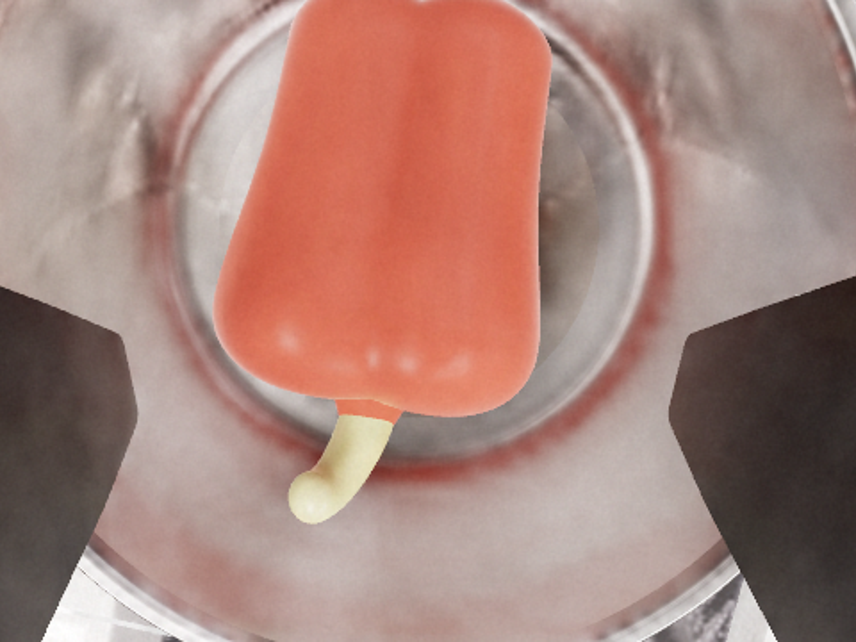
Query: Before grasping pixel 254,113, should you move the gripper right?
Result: No.
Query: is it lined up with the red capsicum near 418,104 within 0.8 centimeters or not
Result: No.
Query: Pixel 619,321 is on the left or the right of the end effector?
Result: Right.
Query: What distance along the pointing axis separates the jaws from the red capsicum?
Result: 3.2 centimeters.
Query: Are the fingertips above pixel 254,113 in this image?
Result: No.
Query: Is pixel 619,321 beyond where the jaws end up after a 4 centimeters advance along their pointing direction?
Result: Yes.
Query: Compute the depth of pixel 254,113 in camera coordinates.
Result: 14.4 centimeters.
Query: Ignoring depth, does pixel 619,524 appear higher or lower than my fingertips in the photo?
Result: Lower.
